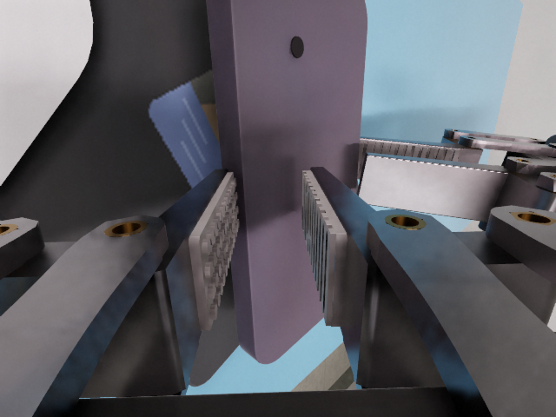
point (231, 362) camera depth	208 millimeters
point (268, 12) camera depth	95 millimeters
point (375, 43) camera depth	238 millimeters
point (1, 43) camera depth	82 millimeters
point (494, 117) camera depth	565 millimeters
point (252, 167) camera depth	105 millimeters
